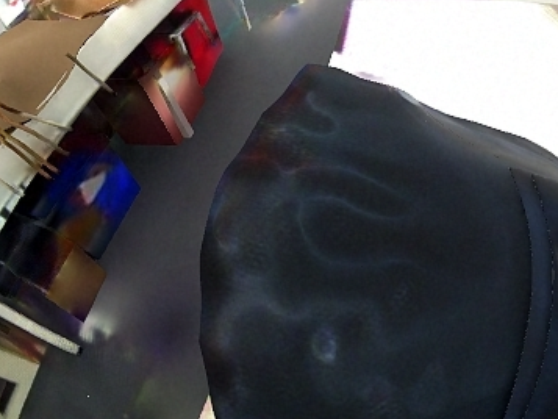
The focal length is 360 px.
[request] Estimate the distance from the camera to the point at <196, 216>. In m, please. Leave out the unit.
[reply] 1.78
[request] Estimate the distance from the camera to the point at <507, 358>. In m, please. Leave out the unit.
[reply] 0.20
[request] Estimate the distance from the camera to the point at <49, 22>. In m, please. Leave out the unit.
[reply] 1.30
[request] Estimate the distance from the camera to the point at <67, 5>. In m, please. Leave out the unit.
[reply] 1.34
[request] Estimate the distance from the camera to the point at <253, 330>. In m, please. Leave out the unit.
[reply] 0.25
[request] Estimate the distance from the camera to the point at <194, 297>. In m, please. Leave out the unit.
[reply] 1.53
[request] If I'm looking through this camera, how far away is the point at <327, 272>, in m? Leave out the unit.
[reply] 0.24
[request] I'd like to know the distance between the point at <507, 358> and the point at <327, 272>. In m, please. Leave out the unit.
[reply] 0.14
